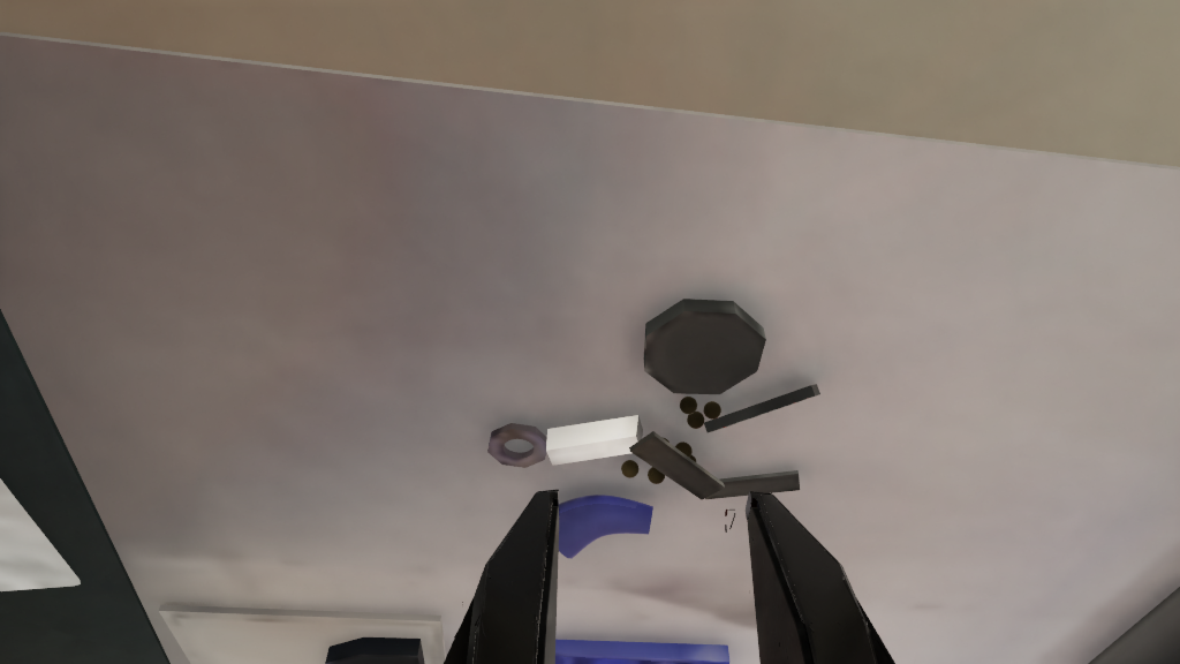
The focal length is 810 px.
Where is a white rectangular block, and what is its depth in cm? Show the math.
Position in the image: (596, 435)
Opposite edges: (546, 447), (642, 432)
Size in pixels = sqrt((642 - 546)^2 + (447 - 432)^2) = 97 px
True size ≈ 1.9 cm
Distance from the camera = focal length * true size / size in pixels = 810 * 1.9 / 97 = 15.9 cm
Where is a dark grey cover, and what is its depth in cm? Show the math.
Position in the image: (713, 334)
Opposite edges: (644, 346), (764, 346)
Size in pixels = 764 - 644 = 120 px
True size ≈ 2.1 cm
Distance from the camera = focal length * true size / size in pixels = 810 * 2.1 / 120 = 14.2 cm
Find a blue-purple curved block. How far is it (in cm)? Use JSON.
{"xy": [579, 522], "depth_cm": 17.1}
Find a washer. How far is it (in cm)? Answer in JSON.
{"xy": [504, 434], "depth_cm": 16.0}
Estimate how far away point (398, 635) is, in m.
0.22
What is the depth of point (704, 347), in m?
0.14
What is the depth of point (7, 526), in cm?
18.5
